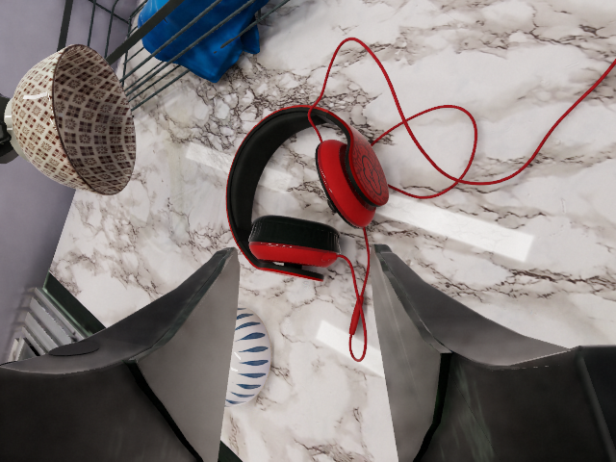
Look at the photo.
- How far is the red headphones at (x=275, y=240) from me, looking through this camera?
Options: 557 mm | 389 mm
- 389 mm
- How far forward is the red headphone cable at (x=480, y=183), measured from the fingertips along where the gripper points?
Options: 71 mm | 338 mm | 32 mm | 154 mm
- 154 mm
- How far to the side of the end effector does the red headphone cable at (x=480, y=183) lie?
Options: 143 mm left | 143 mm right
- 143 mm right
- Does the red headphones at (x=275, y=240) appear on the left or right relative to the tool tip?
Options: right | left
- left
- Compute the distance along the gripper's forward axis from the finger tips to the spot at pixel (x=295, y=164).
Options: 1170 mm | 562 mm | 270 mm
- 270 mm
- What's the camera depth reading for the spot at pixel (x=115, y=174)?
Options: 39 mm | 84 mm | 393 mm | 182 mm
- 393 mm
